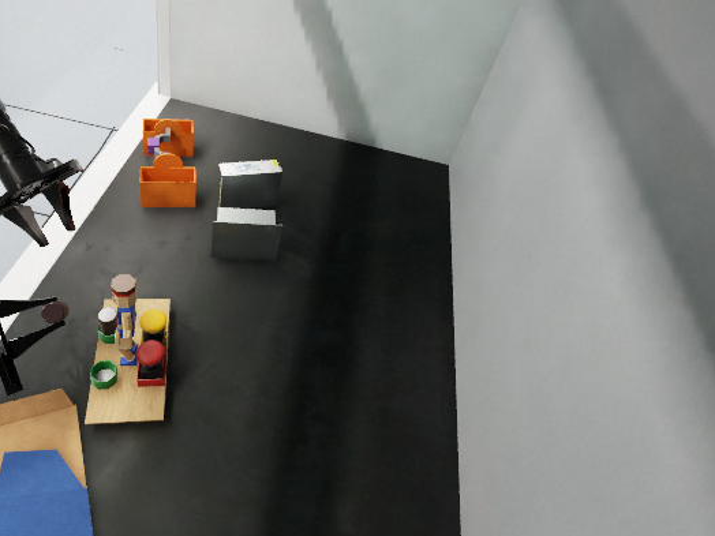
distance from pixel 461,525 to the red push button near 153,349 is roughly 50.6 centimeters
Seen from the camera, the red push button near 153,349 lies at a depth of 76.6 centimeters.
The orange toy near 167,134 and pixel 453,242 are 66.2 centimeters apart.
The orange toy near 167,134 has a depth from the camera of 109.6 centimeters.
